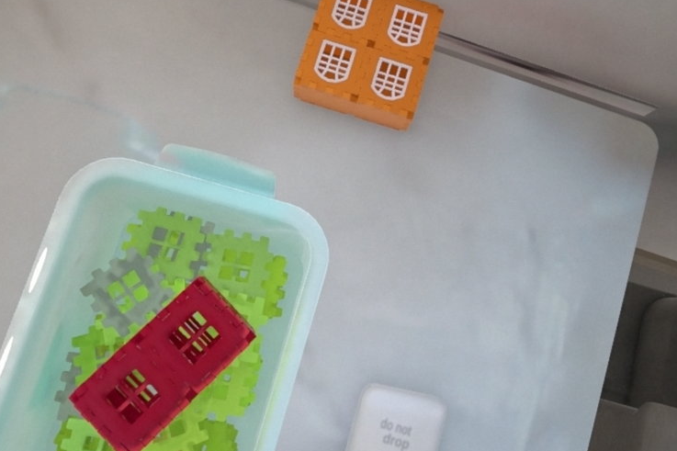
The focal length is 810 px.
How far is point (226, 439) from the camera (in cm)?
59.4
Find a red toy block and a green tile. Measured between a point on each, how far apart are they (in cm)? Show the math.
Red toy block: pixel (124, 426), depth ≈ 47.7 cm
Green tile: pixel (178, 223), depth ≈ 60.7 cm
Offset in the image plane ≈ 10.3 cm
Depth offset = 60.7 - 47.7 = 13.0 cm
Total distance = sqrt(offset in the image plane^2 + depth offset^2) = sqrt(10.3^2 + 13.0^2) = 16.6 cm
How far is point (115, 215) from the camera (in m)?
0.605
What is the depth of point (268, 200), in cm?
54.1
